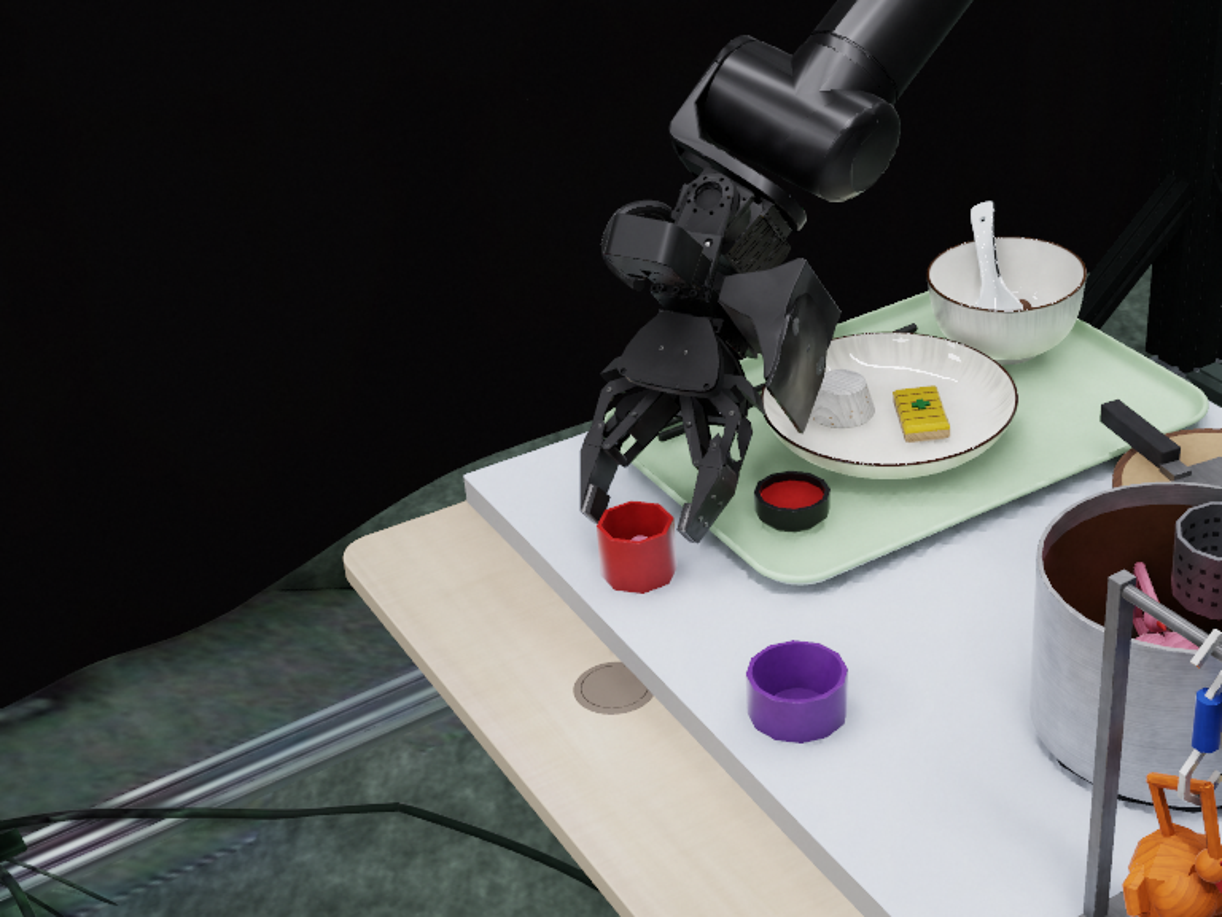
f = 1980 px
In reality, the purple container near (786, 675) is 6 centimetres wide.
The red cup near (629, 554) measures 5 centimetres across.
The actual distance between the rail stand near (1095, 892) and the cleaver near (1133, 425) is close to 41 centimetres.
From the red cup near (629, 554) to the white ceramic spoon near (987, 261) it is 42 centimetres.
